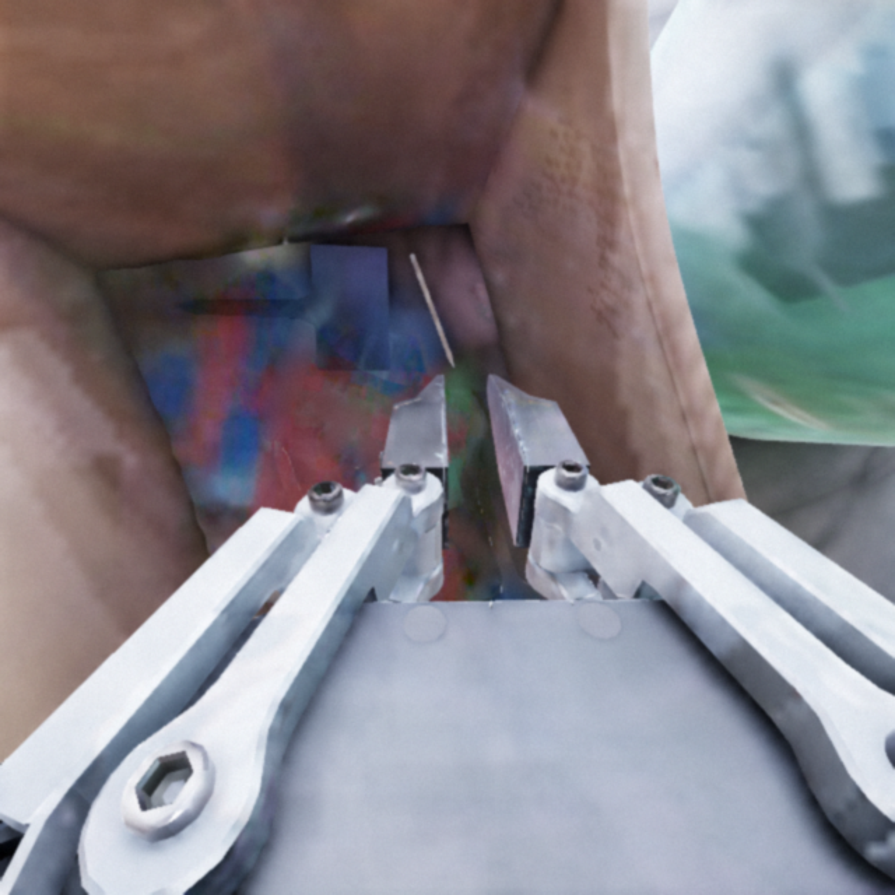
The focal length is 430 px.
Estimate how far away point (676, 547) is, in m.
0.05
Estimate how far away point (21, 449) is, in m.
0.14
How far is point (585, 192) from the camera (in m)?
0.12
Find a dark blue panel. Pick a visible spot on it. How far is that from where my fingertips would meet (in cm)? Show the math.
Where the fingertips would meet: pixel (465, 381), depth ≈ 13.3 cm
Dark blue panel: pixel (350, 278), depth ≈ 21.9 cm
Forward = object depth − fingertip depth = 21.9 − 13.3 = 8.6 cm
Right of the fingertips ≈ -5.5 cm
Down from the fingertips ≈ -6.6 cm
Straight-line distance = √(forward² + right² + down²) = √(8.6² + (-5.5)² + (-6.6)²) = 12.2 cm
